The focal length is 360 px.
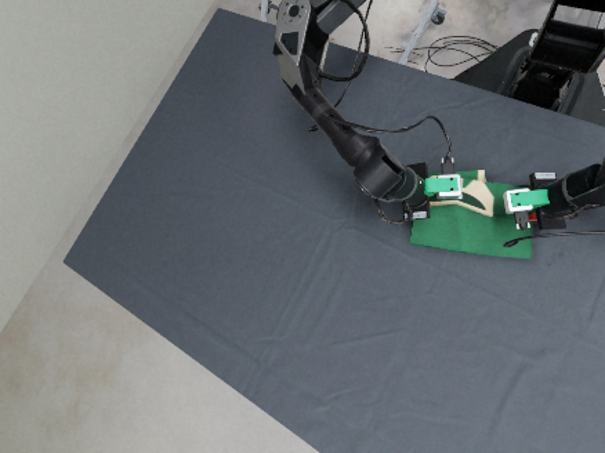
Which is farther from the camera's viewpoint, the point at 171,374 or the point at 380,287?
the point at 171,374

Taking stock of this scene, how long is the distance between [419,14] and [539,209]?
180.4 cm

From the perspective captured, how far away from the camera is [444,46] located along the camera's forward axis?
1.863 metres

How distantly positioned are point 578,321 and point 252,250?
2.321 ft

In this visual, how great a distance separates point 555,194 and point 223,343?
2.463 feet

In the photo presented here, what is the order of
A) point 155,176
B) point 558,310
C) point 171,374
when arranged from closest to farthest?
point 558,310
point 155,176
point 171,374

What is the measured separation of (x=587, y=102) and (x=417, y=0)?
118.1 cm

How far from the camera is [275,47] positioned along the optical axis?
58.6 centimetres

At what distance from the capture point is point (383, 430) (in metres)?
0.722

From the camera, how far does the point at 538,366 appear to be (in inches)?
26.08

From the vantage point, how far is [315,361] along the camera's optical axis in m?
0.794

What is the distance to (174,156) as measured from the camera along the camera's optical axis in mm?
1045

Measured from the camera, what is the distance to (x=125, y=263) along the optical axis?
39.57 inches

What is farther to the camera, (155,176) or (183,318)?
(155,176)

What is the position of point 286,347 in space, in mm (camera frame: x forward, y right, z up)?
(821, -30, -267)

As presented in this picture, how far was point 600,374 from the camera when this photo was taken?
2.062ft

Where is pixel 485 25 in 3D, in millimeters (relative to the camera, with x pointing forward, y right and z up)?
(1836, 992, 1084)

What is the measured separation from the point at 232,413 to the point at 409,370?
4.226ft

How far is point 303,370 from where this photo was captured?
0.797m

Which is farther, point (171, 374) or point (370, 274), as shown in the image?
point (171, 374)

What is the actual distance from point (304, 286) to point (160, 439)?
147.7 centimetres

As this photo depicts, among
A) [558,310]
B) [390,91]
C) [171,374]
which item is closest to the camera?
[558,310]

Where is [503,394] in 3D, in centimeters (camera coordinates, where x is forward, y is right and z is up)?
(67.0, 38.8, -32.1)
